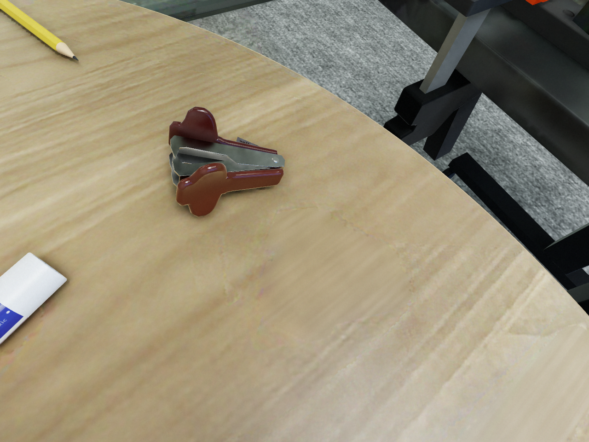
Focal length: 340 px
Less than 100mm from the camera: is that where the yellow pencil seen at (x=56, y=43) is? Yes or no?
no
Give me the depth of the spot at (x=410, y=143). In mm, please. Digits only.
271
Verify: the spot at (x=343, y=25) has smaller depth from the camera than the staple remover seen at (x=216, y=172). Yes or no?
no
